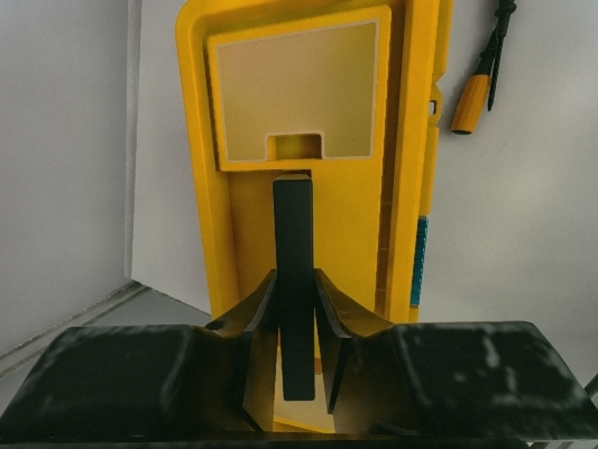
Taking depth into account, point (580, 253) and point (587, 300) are 5.9 cm apart.
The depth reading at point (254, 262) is 19.9 cm.
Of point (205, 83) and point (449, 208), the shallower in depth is point (205, 83).
